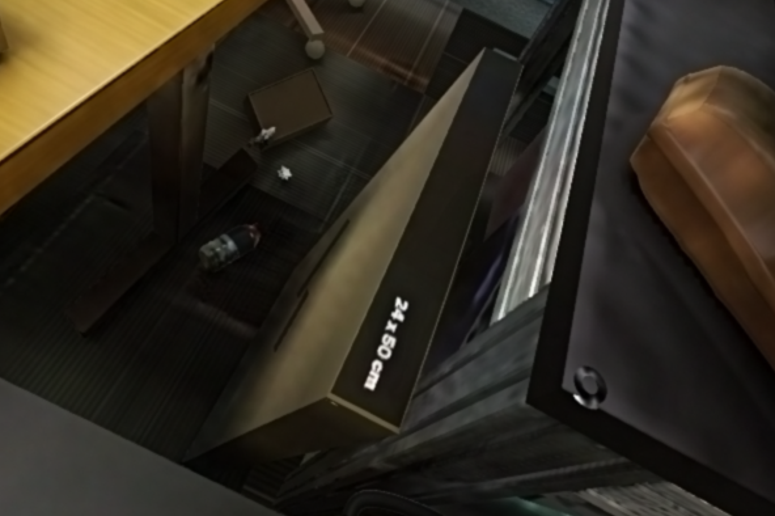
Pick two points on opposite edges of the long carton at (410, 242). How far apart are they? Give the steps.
Actual span ≈ 45.7 cm
Opposite edges: (284, 458), (516, 61)
Apparent span = √((516 - 284)² + (458 - 61)²) = 460 px
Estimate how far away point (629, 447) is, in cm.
14.1
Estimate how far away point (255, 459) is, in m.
0.502
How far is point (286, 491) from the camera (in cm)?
69.4
